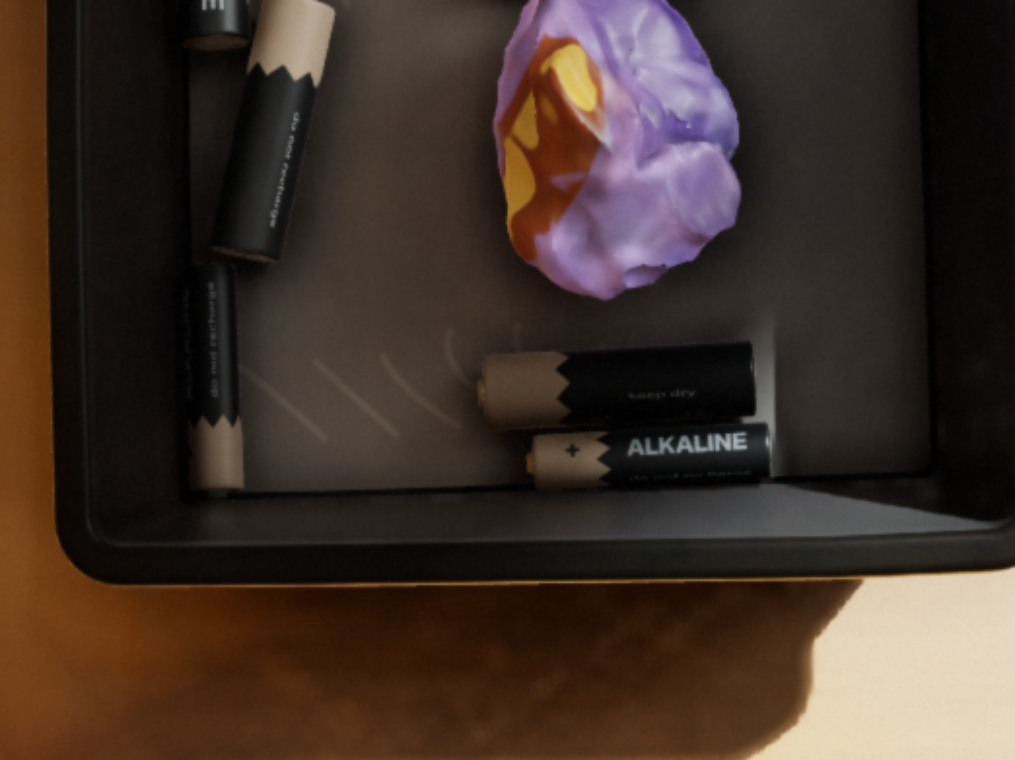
Q1. Tell me how long the battery at column 627, row 393 is, end to end. Measure in centimetres. A rough figure will do. Answer in JSON.
A1. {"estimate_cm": 5}

Q2. From where this photo was taken, how far away is the battery at column 627, row 393? Measure in centimetres. A rough figure will do. Answer in JSON.
A2. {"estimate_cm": 49}

